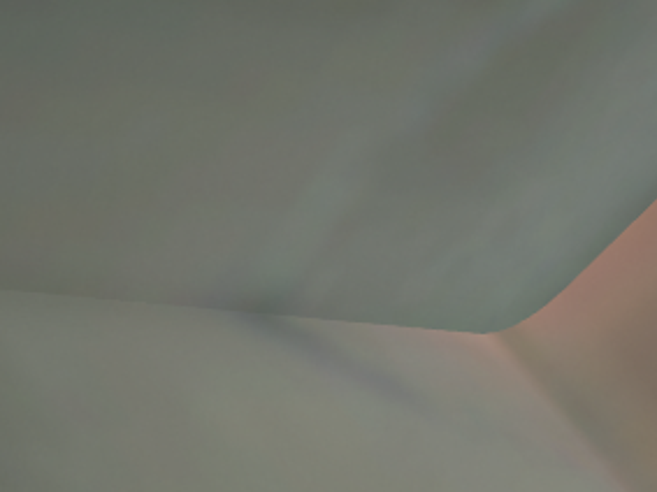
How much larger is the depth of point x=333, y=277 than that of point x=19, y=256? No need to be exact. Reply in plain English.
About 0.03m.
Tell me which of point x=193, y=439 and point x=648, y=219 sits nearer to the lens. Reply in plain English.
Point x=193, y=439 is nearer.
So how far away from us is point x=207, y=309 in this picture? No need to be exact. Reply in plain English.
Somewhere near 0.15m.
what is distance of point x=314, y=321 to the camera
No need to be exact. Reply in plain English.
About 0.16m.
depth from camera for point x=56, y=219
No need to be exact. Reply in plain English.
Close to 0.13m.
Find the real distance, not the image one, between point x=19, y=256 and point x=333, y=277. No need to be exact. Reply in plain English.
The distance is about 0.04m.
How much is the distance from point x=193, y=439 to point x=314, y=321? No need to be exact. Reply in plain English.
Close to 0.03m.
